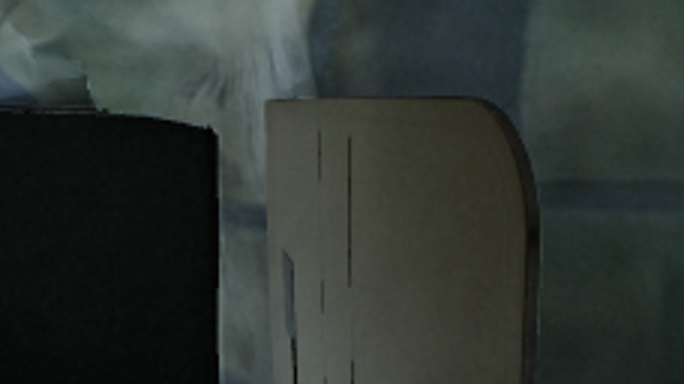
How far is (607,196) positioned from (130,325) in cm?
23.7

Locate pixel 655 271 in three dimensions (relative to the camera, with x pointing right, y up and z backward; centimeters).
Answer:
(10.8, -2.8, -22.9)

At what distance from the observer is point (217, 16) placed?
0.301 meters

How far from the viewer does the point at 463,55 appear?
252 millimetres

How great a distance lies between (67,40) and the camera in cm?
33.3

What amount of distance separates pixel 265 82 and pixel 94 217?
124 mm

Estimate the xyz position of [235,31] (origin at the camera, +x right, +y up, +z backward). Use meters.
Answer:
(-0.043, 0.066, -0.297)

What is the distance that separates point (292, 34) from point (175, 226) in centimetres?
11.4

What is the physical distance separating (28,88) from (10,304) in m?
0.118

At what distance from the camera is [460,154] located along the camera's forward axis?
0.096m

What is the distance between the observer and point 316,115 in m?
0.188

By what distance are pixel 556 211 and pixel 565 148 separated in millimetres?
23

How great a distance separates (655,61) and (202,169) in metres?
0.193

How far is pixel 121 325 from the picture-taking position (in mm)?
352

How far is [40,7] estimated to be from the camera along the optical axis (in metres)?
0.332

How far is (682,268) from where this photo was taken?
224 millimetres

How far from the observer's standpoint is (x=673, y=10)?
219 millimetres

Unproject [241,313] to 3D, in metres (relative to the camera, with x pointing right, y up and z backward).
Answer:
(-0.044, -0.055, -0.313)
